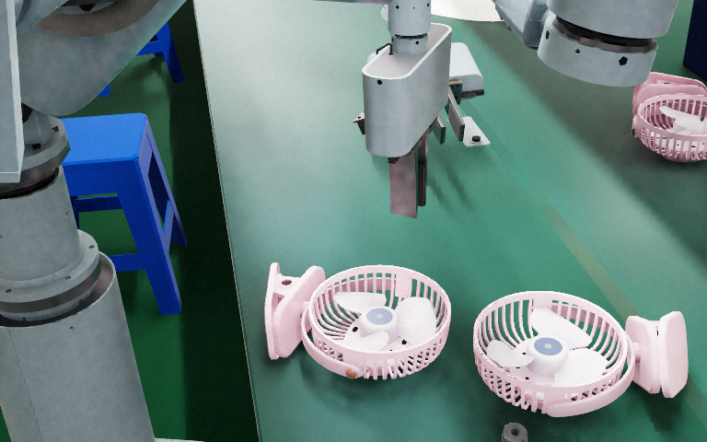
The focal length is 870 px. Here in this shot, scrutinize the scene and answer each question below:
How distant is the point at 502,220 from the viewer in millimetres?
1230

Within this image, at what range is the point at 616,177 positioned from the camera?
4.351ft

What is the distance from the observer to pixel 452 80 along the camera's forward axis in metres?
1.244

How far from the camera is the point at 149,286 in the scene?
2.433 m

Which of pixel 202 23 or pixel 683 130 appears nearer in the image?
pixel 683 130

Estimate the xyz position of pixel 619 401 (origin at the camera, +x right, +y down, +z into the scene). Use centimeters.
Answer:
(28.0, 19.0, 91.4)

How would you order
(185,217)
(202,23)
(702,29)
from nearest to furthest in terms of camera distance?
(702,29), (202,23), (185,217)

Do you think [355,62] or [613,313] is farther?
[355,62]

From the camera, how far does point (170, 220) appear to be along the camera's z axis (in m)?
2.432

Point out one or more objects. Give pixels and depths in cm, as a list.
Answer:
- pink fan [380,354]: 88.6 cm

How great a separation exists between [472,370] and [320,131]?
65.3 centimetres

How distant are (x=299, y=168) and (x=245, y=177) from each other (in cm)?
8.8

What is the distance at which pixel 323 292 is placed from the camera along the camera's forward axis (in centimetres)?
101.0

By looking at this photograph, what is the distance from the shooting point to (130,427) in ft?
3.458

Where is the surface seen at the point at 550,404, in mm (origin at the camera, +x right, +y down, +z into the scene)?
(192, 179, 844)

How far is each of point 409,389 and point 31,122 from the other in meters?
0.479

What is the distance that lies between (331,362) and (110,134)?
150.5 centimetres

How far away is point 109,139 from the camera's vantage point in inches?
87.16
